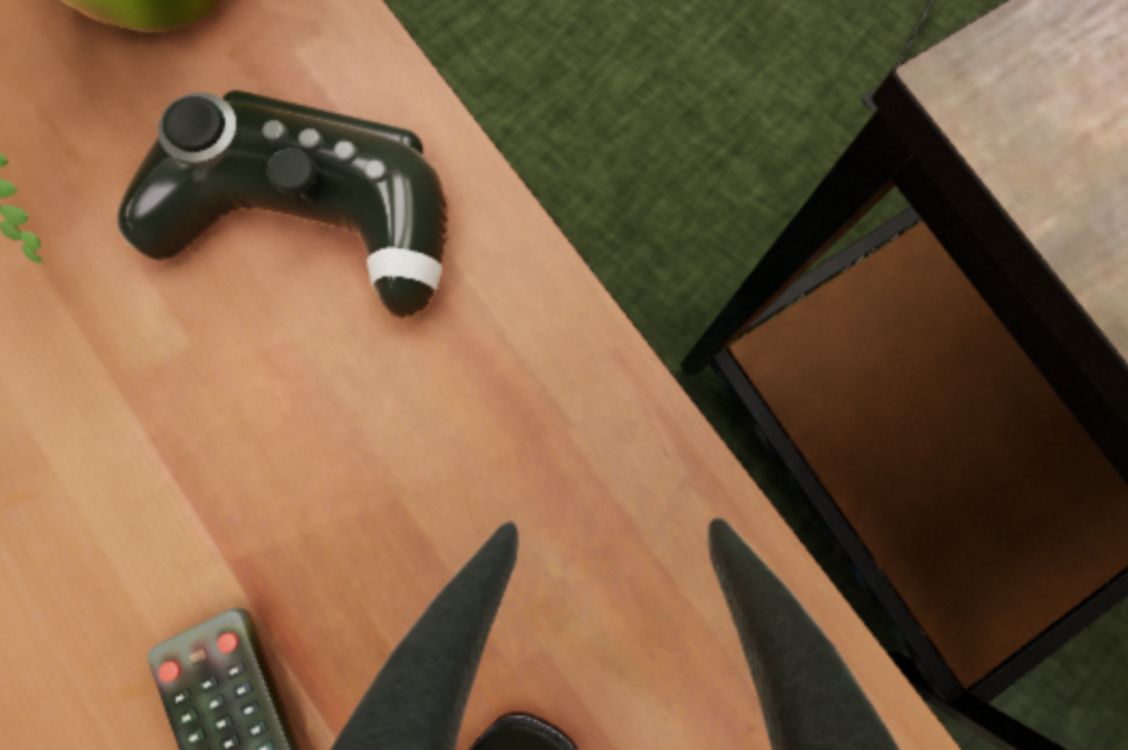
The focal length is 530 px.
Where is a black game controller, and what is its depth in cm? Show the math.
Location: (185, 189)
Edges: (141, 161), (446, 233)
Size in the image = sqrt((446 - 141)^2 + (233 - 161)^2) = 313 px
True size: about 14.6 cm
Depth = focal length * true size / size in the image = 530 * 14.6 / 313 = 24.7 cm
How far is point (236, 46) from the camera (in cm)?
30.3
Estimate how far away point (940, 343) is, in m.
0.61
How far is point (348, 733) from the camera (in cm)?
9.3
